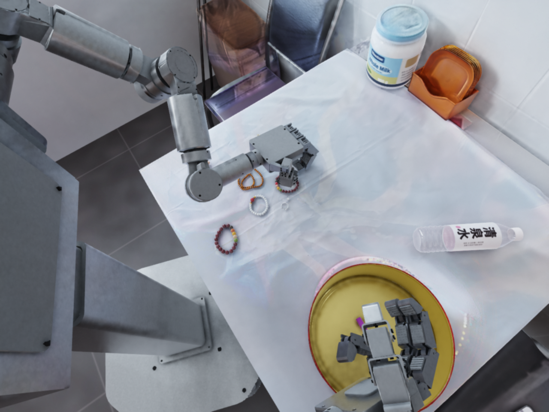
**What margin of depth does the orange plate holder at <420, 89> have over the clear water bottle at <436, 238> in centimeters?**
My estimate is 23.0cm.

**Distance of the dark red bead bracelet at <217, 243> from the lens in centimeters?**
Roughly 79.5cm from the viewpoint.

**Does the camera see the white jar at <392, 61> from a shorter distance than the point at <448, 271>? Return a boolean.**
false

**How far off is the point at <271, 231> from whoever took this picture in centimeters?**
Estimated at 80.4cm.

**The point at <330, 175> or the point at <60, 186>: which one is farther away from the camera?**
The point at <330, 175>.

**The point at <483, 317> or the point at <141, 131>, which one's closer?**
The point at <483, 317> is nearer.

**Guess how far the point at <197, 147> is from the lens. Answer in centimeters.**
I'd estimate 66.0cm.

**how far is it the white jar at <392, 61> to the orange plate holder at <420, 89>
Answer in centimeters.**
Straight line: 12.3cm.

